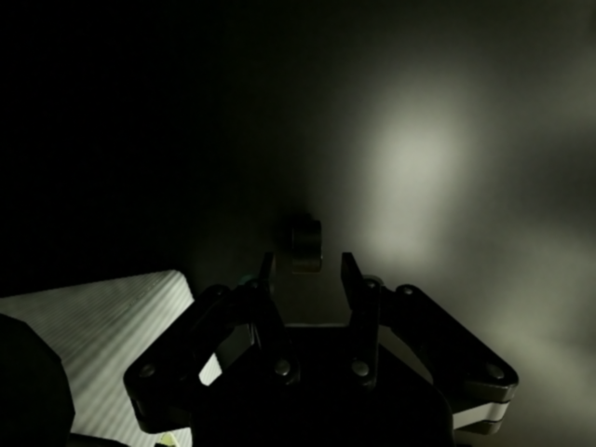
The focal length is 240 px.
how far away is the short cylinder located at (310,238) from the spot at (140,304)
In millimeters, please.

That's roughly 143 millimeters.

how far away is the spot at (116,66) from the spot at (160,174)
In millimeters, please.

That's roughly 88 millimeters.

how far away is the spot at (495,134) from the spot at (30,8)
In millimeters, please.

That's roughly 384 millimeters.

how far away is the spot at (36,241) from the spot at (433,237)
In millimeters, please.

That's roughly 401 millimeters.

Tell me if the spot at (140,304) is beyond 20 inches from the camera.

no

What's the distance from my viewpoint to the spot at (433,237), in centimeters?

Close to 25 centimeters.

